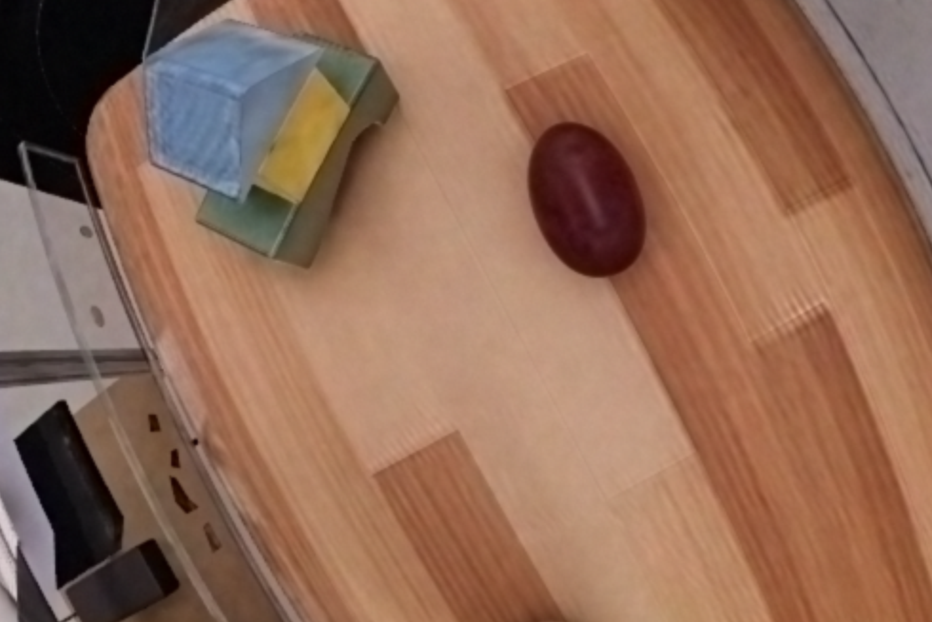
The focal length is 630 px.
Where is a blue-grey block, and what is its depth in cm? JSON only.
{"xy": [191, 111], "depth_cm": 10.7}
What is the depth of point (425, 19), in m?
0.175
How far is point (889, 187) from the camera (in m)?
0.180
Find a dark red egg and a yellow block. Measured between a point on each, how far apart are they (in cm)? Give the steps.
Dark red egg: pixel (571, 213), depth ≈ 16.7 cm
Yellow block: pixel (293, 166), depth ≈ 13.7 cm
Gap in the image plane ≈ 6.8 cm
Depth gap = 16.7 − 13.7 = 3.0 cm
Total distance = √(gap in the image plane² + depth gap²) = √(6.8² + 3.0²) = 7.4 cm
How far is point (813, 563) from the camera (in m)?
0.189
